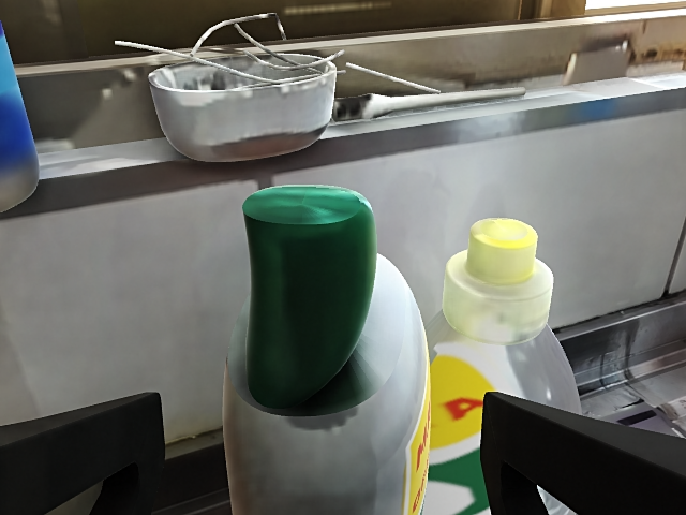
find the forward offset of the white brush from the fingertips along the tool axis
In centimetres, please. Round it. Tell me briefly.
Around 27 centimeters forward.
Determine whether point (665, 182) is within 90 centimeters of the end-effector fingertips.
Yes
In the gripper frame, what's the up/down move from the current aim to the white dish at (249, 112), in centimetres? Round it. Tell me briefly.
About 5 centimeters up.
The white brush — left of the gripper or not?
No
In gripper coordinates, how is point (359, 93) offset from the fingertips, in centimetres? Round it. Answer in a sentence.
Move 1 centimeter to the right, 5 centimeters up and 29 centimeters forward.
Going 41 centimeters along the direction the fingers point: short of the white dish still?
No
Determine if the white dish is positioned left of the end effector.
Yes
